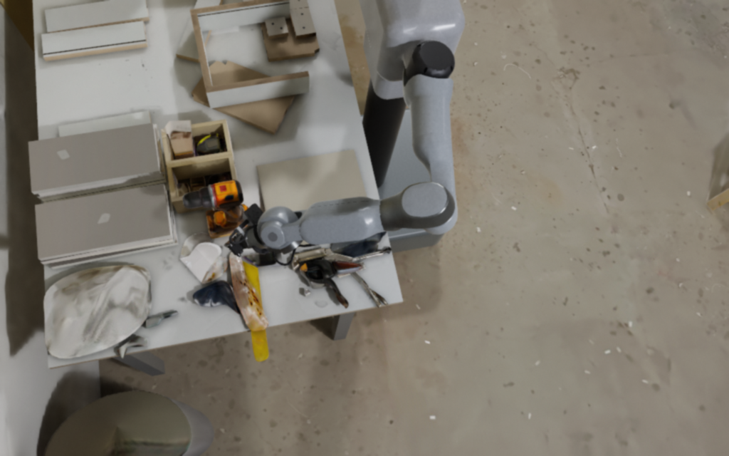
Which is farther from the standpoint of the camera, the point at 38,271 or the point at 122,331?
the point at 38,271

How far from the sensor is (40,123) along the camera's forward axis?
1744 mm

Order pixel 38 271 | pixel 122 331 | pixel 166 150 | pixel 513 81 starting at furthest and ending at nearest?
pixel 513 81
pixel 38 271
pixel 166 150
pixel 122 331

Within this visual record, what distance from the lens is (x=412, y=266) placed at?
8.640ft

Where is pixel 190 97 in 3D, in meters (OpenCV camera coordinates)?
(-0.516, -0.387, 1.815)

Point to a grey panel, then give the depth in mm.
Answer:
(73, 159), 1620 mm

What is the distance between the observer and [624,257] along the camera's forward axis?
272.9 centimetres

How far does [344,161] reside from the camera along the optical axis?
1779mm

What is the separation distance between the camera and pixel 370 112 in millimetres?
1938

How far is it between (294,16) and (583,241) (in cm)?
162.5

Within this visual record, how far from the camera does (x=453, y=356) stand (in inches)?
99.15

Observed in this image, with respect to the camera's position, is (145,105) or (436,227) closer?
(436,227)

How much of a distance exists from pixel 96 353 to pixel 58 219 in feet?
1.16

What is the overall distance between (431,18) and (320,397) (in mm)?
1569

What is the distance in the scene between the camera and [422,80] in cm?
135.9

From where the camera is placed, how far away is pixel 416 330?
254.2cm

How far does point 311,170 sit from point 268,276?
1.083 feet

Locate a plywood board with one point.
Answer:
(268,110)

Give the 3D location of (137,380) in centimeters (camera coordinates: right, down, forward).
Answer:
(-88.1, 59.4, 238.0)
